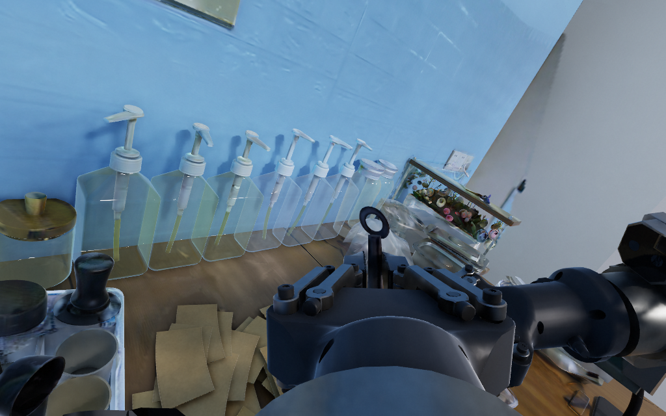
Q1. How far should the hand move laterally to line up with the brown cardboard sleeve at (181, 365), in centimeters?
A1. left 24.7 cm

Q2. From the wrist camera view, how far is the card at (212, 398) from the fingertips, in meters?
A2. ~0.330 m

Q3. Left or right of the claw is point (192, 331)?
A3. left

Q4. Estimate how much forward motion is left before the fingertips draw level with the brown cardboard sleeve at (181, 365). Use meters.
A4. ~0.152 m

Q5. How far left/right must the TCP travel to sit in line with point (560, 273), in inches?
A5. right 6.3 in

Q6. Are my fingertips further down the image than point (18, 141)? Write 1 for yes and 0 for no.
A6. 1

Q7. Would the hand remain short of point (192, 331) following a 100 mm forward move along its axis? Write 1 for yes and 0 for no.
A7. 1

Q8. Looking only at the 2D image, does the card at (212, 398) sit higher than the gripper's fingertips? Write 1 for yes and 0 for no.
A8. 0

